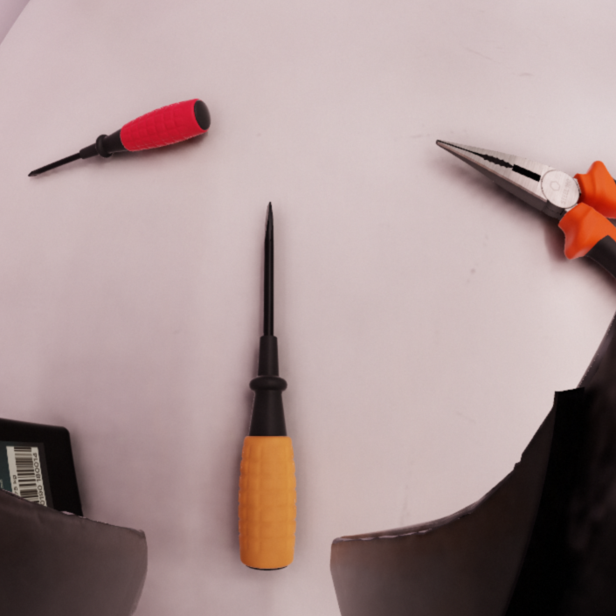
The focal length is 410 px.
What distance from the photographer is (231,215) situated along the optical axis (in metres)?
0.20

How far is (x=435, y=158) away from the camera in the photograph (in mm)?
183

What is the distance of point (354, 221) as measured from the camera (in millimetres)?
185

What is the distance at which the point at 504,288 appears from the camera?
16.2 centimetres

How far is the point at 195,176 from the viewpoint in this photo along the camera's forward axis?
0.21 metres

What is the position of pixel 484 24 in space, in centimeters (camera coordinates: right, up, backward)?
(11.8, 17.3, -19.7)

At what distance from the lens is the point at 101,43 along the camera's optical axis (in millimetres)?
285

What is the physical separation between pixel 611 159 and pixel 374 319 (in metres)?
0.15

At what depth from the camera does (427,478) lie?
15.1cm

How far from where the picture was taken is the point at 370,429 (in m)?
0.16

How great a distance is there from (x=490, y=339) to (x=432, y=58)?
0.527ft

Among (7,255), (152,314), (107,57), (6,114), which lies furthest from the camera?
(6,114)

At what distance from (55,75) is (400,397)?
0.40m

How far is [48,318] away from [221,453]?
138 millimetres

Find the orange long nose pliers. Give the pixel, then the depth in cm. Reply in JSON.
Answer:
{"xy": [588, 235], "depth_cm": 13.9}

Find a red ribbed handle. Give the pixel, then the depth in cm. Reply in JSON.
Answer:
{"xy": [159, 130], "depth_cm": 20.4}

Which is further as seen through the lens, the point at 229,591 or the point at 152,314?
the point at 152,314

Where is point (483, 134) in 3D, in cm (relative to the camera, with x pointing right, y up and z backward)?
(9.1, 8.4, -18.1)
